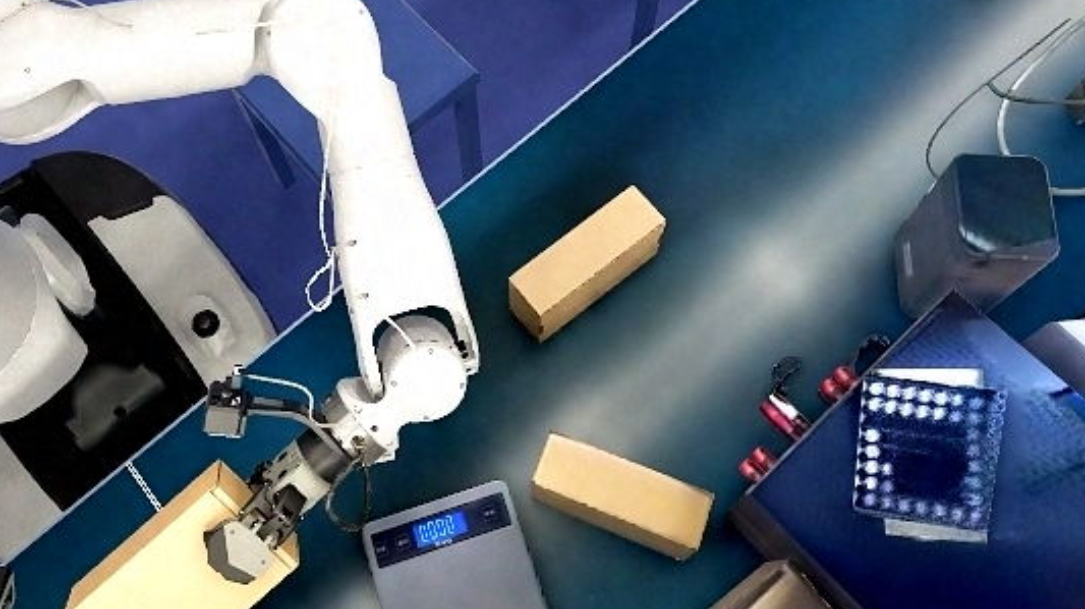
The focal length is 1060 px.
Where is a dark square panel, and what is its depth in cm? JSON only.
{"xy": [931, 473], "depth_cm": 105.6}
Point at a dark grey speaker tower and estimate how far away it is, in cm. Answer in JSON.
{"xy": [982, 208], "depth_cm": 112.8}
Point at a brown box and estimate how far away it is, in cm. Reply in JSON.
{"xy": [678, 518], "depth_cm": 110.6}
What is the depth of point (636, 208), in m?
1.265
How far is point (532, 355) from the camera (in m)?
1.310
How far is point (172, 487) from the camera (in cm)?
127.2
